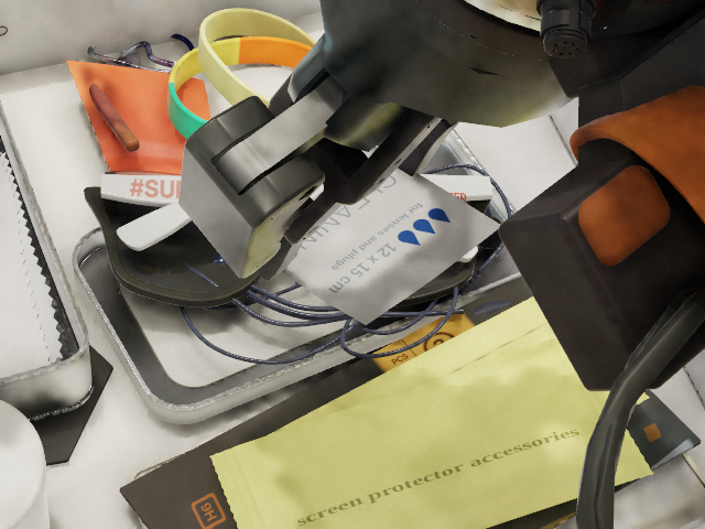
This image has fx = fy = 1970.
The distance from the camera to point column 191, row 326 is 67 cm.
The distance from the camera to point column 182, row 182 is 49 cm.
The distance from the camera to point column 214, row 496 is 63 cm.
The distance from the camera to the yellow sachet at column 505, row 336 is 67 cm.
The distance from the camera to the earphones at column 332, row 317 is 67 cm.
